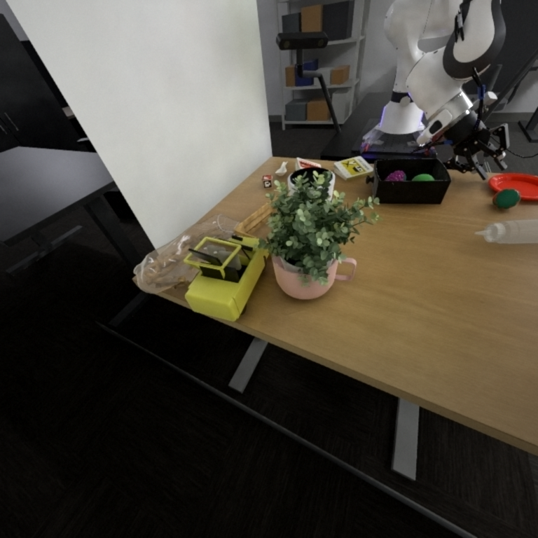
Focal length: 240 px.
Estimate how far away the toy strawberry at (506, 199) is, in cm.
54.9
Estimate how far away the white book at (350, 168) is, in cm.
76.9
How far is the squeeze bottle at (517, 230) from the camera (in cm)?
47.0
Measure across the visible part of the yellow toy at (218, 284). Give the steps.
True size ≈ 16.8 cm
Opposite edges: (211, 315), (232, 234)
Size in the image = sqrt((232 - 211)^2 + (315 - 234)^2) = 84 px
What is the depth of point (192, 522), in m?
0.808
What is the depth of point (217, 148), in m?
0.698
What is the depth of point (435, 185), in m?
0.582
